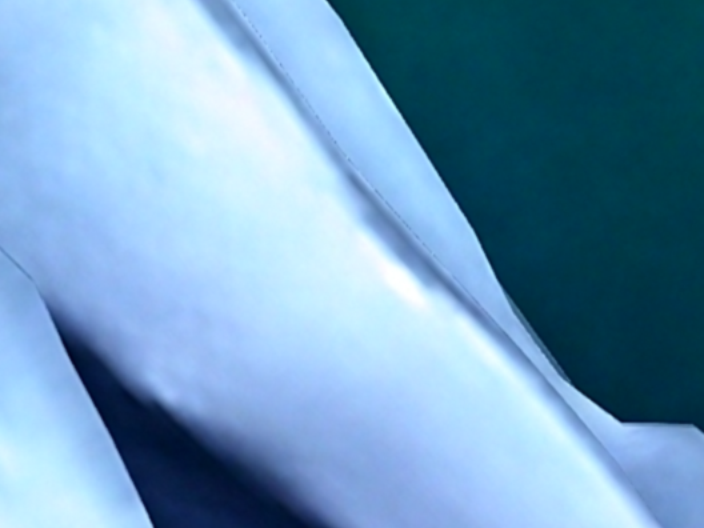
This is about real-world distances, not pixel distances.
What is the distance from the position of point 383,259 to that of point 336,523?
0.107 ft

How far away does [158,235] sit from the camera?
177mm

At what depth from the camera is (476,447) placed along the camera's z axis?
195mm

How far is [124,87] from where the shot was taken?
0.561ft

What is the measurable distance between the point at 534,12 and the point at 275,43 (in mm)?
87

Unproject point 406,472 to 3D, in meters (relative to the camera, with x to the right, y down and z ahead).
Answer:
(0.006, 0.025, 0.193)

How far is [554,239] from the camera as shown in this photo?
0.951 feet

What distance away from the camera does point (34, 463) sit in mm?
172

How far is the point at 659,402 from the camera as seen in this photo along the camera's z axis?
0.309 meters

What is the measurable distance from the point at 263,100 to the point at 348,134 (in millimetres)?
25

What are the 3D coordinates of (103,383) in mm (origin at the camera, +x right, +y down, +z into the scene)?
(-28, 14, 181)

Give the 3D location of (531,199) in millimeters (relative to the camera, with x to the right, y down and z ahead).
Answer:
(31, -11, 286)

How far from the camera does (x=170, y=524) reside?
0.189 meters

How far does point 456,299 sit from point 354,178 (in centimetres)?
2.0

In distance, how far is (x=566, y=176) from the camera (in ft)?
0.933

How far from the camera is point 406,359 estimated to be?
18.9 cm

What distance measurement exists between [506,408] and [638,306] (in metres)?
0.109
